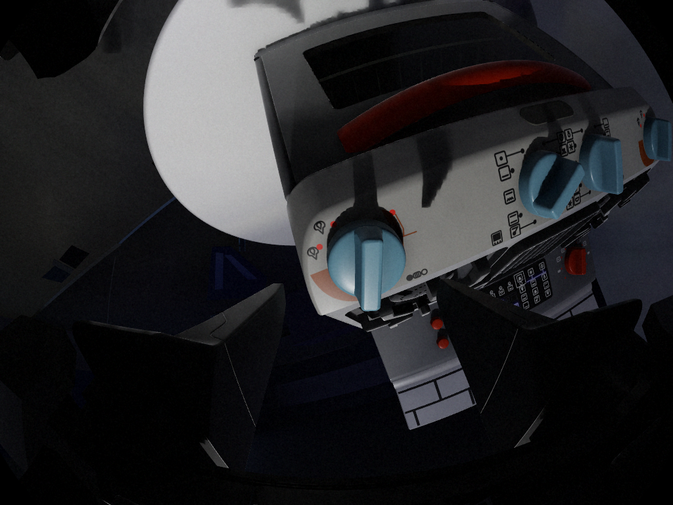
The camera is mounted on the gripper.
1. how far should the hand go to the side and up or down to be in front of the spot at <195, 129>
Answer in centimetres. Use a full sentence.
In its own frame, the gripper should go toward the spot at <195, 129> by 24.8 cm to the left and 11.5 cm up.
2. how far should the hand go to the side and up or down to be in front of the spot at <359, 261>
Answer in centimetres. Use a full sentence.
In its own frame, the gripper should go toward the spot at <359, 261> by 0.1 cm to the left and 0.9 cm up.
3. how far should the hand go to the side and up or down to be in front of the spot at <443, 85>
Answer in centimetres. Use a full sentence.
In its own frame, the gripper should go toward the spot at <443, 85> by 6.3 cm to the right and 11.0 cm up.
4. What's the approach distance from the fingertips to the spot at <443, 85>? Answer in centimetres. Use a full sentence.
The approach depth from the fingertips to the spot at <443, 85> is about 8.5 cm.
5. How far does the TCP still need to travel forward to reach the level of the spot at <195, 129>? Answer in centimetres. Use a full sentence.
The spot at <195, 129> lies ahead of the gripper tips, along the gripper axis, by 32.6 cm.
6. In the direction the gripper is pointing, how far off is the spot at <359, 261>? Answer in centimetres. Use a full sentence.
Along the tool axis, the spot at <359, 261> sits beyond the tool tip by 1.4 cm.
